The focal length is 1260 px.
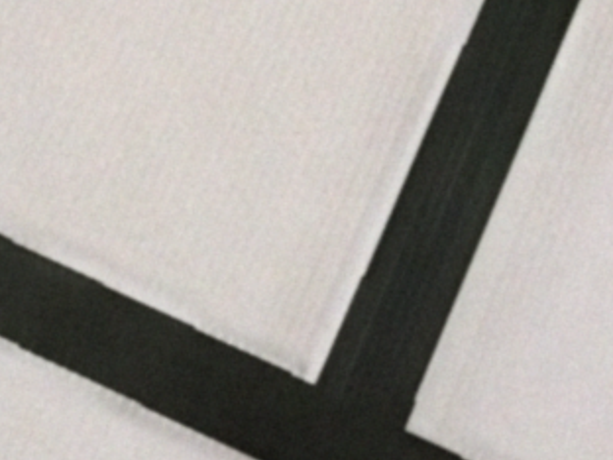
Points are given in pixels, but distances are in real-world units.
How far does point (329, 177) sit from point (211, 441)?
0.043 m

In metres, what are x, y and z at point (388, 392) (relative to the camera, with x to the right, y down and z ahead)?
(0.012, 0.024, 0.190)

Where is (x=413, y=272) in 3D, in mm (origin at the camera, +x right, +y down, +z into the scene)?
(16, 6, 192)

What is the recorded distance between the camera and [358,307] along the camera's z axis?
191 mm

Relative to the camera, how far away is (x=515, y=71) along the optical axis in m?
0.196

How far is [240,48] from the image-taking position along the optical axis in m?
0.196

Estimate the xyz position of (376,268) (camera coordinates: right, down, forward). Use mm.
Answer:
(11, 6, 192)

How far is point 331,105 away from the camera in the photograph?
0.639 ft

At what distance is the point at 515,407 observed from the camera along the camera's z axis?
7.46 inches

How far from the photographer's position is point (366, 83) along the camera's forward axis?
19.5 centimetres

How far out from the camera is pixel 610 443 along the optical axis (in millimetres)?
189

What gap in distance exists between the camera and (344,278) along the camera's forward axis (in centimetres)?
19.2

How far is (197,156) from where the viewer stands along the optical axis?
0.194 meters
